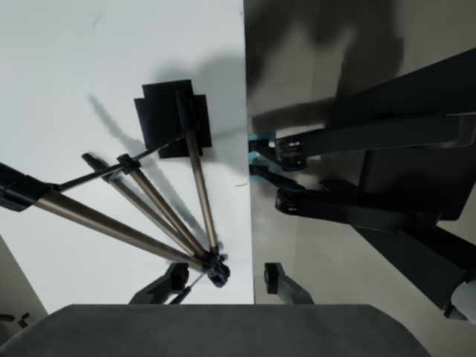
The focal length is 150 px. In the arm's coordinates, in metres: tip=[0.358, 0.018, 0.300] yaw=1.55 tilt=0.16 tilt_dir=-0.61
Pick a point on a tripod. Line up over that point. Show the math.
Tripod: at (33, 193)
Where the gripper would land: (241, 188)
Offset right in the picture ≈ -0.184 m
Offset up in the picture ≈ 0.068 m (measured parallel to the ground, though from here the point appears below the landing spot)
Picture right, in the arm's axes = (cos(yaw), sin(yaw)) = (cos(1.55), sin(1.55)) = (0.021, 1.000)
Picture up, in the arm's axes = (-sin(yaw), cos(yaw)) = (-1.000, 0.021)
Move = offset right × picture right + offset up × picture up = -0.184 × (0.021, 1.000) + 0.068 × (-1.000, 0.021) = (-0.072, -0.183) m
New position = tip + move = (0.358, 0.018) + (-0.072, -0.183) = (0.286, -0.165) m
Length of the move = √((-0.072)² + (-0.183)²) = 0.197 m
Lined up before moving (within 0.02 m)? 0.197 ≥ 0.02, so no
